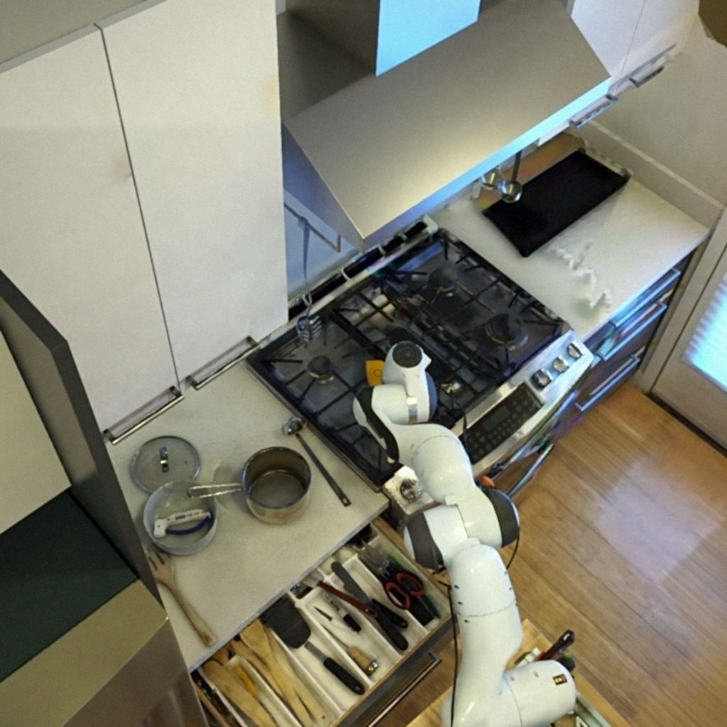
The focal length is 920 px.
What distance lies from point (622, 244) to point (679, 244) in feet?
0.607

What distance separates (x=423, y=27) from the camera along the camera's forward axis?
5.970ft

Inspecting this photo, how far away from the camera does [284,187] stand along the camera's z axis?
6.070 ft

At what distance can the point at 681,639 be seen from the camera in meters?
3.085

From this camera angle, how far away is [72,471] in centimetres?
125.4

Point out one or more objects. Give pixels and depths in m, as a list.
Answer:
- cabinet door (223,292): 1.781 m
- kitchen scissors (379,569): 2.337 m
- hanging metal utensil (302,321): 2.139 m
- open drawer (425,651): 2.159 m
- black stove grate (356,290): 2.670 m
- black rectangular tray (582,178): 3.043 m

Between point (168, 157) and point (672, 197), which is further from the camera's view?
point (672, 197)

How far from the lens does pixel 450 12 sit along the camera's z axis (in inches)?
72.88

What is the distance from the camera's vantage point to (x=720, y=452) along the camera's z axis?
11.446 feet

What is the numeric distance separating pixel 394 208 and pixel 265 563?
0.954m

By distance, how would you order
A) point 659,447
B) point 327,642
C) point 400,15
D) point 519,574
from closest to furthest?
point 400,15
point 327,642
point 519,574
point 659,447

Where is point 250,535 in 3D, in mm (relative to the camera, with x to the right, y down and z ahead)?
(-279, 425, 2264)

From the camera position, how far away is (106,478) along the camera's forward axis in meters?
1.109

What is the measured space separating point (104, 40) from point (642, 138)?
2170 millimetres

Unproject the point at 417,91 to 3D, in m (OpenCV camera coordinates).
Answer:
(0.108, -0.546, 1.841)

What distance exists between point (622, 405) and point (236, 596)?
1993 mm

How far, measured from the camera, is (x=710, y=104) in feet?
8.901

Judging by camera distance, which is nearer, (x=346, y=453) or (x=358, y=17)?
(x=358, y=17)
